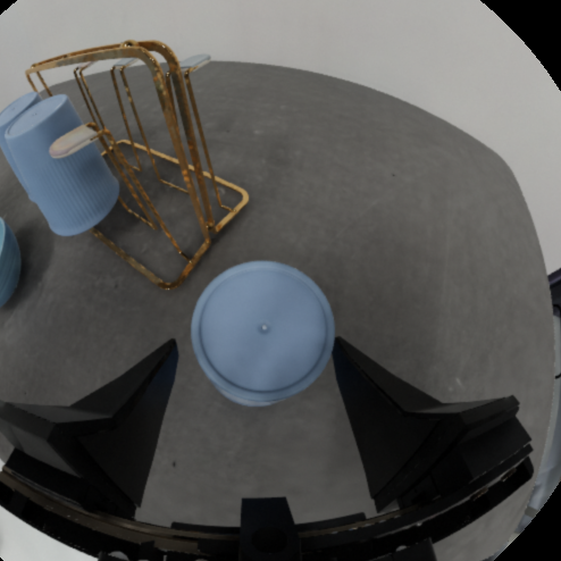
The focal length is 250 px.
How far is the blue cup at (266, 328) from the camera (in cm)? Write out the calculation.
Physical span ≈ 5.6 cm
Edges: (198, 363), (326, 299)
Span in the image = sqrt((326 - 198)^2 + (363 - 299)^2) = 143 px
Depth = focal length * physical span / span in the image = 250 * 5.6 / 143 = 9.8 cm
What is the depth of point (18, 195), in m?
0.273
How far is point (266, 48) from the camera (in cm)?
36.0
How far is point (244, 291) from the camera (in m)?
0.101
